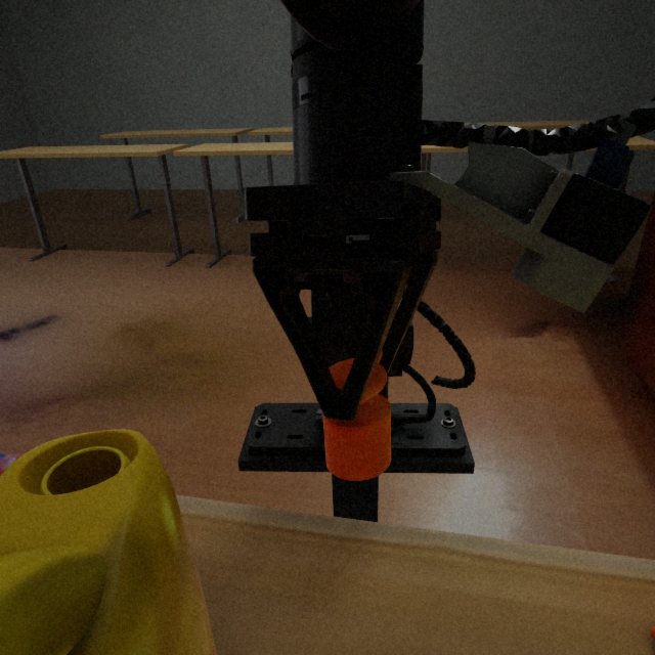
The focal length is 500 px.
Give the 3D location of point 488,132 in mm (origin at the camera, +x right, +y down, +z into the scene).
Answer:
(65, -78, 199)

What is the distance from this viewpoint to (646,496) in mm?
1309

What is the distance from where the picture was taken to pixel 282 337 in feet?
7.291

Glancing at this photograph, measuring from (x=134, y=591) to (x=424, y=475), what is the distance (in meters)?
1.372

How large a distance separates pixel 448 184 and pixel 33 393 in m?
2.070

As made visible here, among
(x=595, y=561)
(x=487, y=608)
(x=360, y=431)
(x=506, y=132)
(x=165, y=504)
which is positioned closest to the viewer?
(x=165, y=504)

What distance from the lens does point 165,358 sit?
2.084 m

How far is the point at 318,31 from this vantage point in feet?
0.567

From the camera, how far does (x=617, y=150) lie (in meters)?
0.185

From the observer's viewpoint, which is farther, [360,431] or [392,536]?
[392,536]

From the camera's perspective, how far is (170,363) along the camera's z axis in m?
2.043

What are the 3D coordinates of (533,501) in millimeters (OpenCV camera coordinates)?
(543, 459, 1308)

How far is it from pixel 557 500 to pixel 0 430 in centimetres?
175.2

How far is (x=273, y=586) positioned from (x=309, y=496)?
1055 mm

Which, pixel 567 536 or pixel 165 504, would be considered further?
pixel 567 536

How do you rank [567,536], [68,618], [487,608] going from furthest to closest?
1. [567,536]
2. [487,608]
3. [68,618]

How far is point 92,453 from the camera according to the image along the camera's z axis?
0.597ft

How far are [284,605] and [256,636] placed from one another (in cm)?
2.5

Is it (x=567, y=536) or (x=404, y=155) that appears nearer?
(x=404, y=155)

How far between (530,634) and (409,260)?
0.256 m

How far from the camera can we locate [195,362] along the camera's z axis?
6.703 feet

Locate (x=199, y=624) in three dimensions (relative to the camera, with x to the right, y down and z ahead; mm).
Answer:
(-43, 101, 168)

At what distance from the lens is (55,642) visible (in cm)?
9.8
